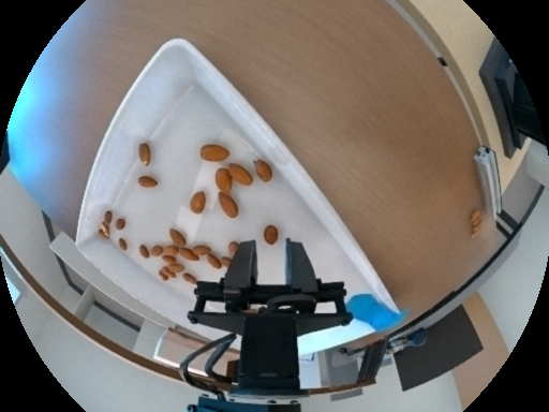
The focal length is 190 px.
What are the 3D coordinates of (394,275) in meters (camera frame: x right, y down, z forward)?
(0.158, 0.091, 0.208)

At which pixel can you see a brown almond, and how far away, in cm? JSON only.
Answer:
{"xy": [271, 239], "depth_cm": 15.9}

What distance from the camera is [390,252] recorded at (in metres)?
0.185

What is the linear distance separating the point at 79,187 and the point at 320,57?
0.271 metres

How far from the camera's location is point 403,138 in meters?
0.121

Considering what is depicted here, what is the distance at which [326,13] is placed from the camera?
3.02 inches

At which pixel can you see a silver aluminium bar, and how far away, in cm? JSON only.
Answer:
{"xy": [491, 199], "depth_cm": 12.4}

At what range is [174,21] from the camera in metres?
0.076

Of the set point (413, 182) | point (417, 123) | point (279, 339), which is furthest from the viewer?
point (413, 182)

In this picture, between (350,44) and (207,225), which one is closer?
(350,44)

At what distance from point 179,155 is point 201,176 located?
0.077 ft

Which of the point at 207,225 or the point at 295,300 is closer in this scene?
the point at 295,300

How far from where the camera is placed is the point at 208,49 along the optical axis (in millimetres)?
91

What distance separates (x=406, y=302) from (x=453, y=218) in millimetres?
185

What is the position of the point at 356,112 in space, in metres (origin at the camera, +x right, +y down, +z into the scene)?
(0.057, -0.065, 0.114)

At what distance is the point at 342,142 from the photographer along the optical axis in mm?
126

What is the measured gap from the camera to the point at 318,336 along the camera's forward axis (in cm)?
26.6

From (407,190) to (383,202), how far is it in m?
0.028

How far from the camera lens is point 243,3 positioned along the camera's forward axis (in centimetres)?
7.4
